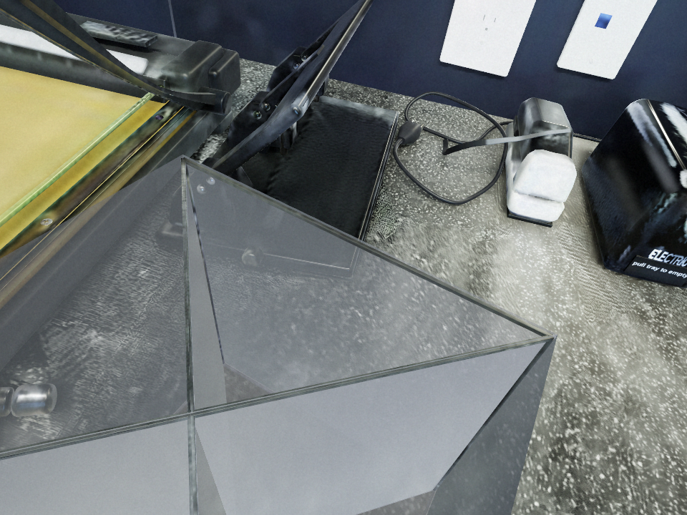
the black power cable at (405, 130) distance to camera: 477 millimetres
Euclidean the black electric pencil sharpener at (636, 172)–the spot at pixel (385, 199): 226 millimetres
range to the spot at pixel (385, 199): 419 millimetres
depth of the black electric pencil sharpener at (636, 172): 367 millimetres
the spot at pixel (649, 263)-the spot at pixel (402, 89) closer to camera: the spot at pixel (649, 263)
